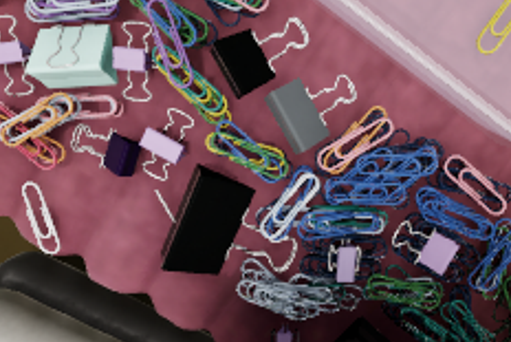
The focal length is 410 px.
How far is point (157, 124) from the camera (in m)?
0.156
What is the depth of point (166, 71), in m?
0.139
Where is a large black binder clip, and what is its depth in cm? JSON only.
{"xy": [203, 206], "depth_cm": 14.6}
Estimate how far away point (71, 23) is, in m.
0.145
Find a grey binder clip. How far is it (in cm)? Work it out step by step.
Location: (309, 133)
Edges: (279, 125), (352, 84)
Apparent span = sqrt((352 - 279)**2 + (125 - 84)**2) = 84 px
Physical span ~ 3.1 cm
Distance from the camera = focal length * physical span / apparent span = 410 * 3.1 / 84 = 15.1 cm
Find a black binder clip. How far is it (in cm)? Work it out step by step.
Location: (241, 65)
Edges: (222, 72), (303, 26)
Apparent span = sqrt((303 - 222)**2 + (72 - 26)**2) = 93 px
Physical span ~ 3.4 cm
Distance from the camera = focal length * physical span / apparent span = 410 * 3.4 / 93 = 15.0 cm
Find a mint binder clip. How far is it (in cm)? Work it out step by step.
Location: (60, 60)
Edges: (72, 27), (72, 88)
Apparent span = 88 - 27 = 61 px
Physical span ~ 2.1 cm
Distance from the camera = focal length * physical span / apparent span = 410 * 2.1 / 61 = 14.1 cm
